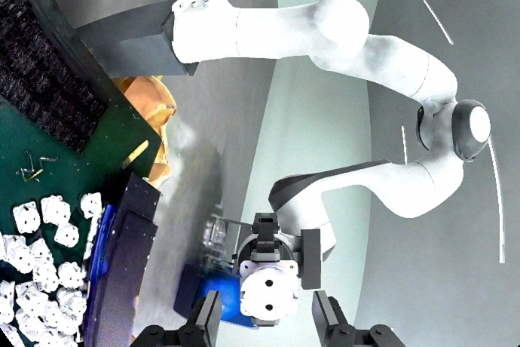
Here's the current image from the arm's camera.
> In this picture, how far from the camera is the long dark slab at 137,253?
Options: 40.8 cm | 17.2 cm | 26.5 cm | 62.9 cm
40.8 cm
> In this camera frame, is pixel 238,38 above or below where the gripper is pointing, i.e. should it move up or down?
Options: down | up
up
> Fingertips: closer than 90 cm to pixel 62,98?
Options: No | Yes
Yes
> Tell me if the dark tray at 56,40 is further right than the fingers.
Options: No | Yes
No
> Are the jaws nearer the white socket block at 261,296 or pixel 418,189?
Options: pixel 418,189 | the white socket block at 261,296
the white socket block at 261,296
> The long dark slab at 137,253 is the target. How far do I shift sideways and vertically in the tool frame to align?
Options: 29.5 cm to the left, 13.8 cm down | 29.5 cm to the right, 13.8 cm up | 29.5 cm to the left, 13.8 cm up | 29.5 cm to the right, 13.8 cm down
29.5 cm to the left, 13.8 cm down
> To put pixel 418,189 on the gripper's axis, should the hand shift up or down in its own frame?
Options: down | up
up
